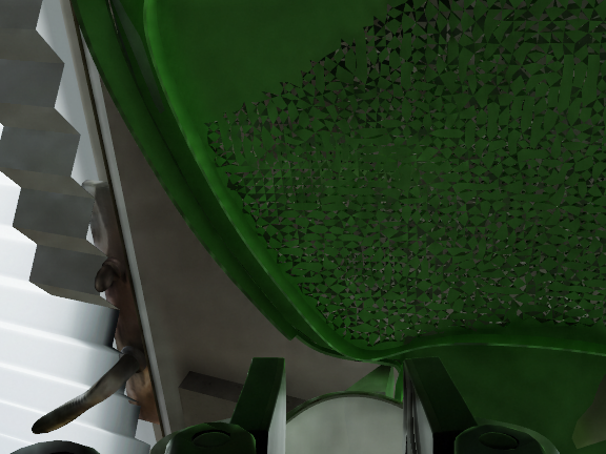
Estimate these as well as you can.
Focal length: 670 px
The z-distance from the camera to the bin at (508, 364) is 23.8 cm.
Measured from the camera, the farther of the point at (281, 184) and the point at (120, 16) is the point at (281, 184).
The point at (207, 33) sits 19.2 cm from the camera.
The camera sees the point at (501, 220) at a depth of 21.9 cm.
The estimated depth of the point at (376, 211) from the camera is 22.9 cm.
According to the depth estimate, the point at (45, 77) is 47.2 cm from the camera.
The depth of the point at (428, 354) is 25.3 cm.
